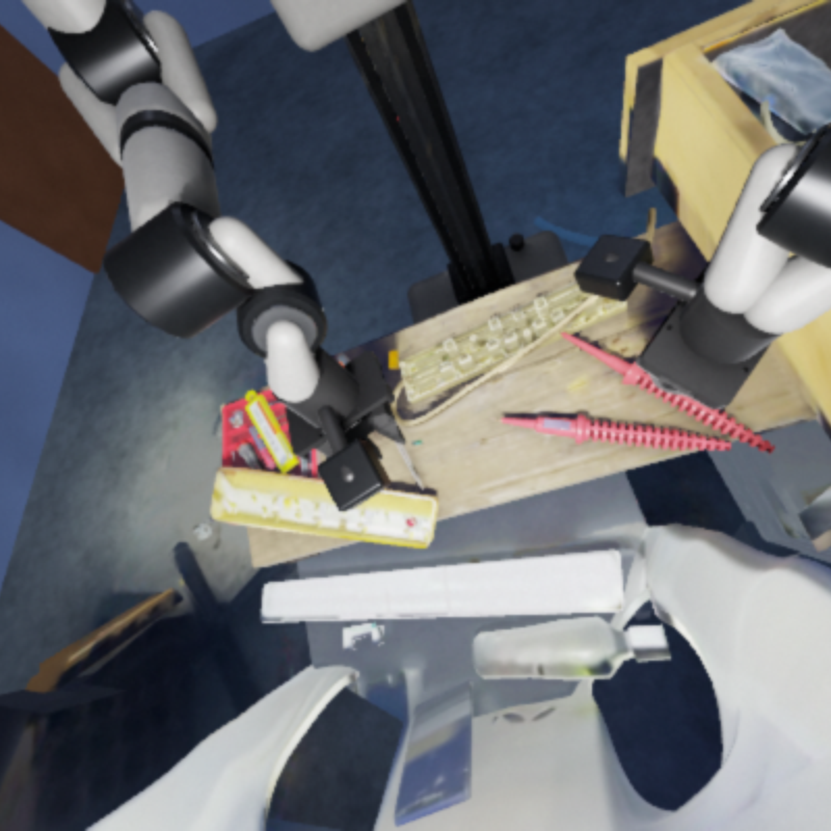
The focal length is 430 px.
Q: In this picture, how far from the camera is the long white bar?
A: About 50.4 centimeters from the camera.
Q: Compare the depth of the yellow plastic cover and the red test probe at <640, 377>. Which is farther?
A: The yellow plastic cover, it's more distant.
Q: How far does the clear bottle at <603, 647> extend at its longest?
A: Probably 15.8 centimeters.
